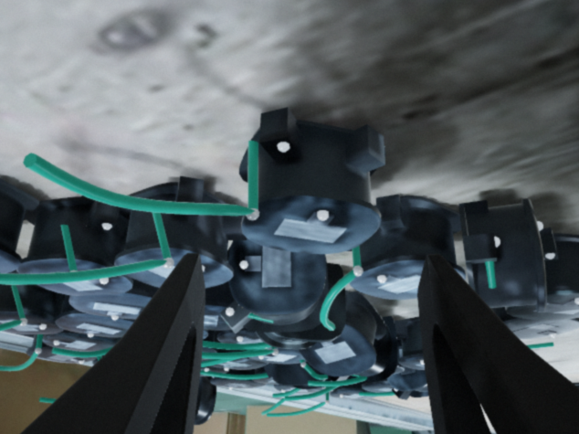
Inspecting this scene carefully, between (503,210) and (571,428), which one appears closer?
(571,428)

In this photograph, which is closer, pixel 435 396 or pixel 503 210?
pixel 435 396

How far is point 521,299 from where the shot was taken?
16.6 cm

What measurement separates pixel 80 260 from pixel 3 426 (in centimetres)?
20.8

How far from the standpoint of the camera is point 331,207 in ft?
0.43

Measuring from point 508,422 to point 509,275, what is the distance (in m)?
0.09

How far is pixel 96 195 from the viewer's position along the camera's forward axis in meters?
0.10

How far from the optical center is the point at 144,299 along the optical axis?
19.9cm

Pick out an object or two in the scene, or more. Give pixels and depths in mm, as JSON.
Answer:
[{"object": "black component", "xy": [294, 198], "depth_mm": 128}]

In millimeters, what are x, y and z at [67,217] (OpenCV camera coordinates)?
(-69, 0, 174)

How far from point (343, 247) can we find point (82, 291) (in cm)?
9.5

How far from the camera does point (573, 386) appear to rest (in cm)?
8.2

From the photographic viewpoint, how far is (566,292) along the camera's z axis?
18.4 centimetres

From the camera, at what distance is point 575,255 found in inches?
7.54

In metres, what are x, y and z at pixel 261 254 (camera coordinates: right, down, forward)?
(-0.009, 0.013, 0.187)

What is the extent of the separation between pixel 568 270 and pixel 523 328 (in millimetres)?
46

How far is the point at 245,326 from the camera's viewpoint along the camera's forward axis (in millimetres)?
197

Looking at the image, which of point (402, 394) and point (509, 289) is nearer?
point (509, 289)
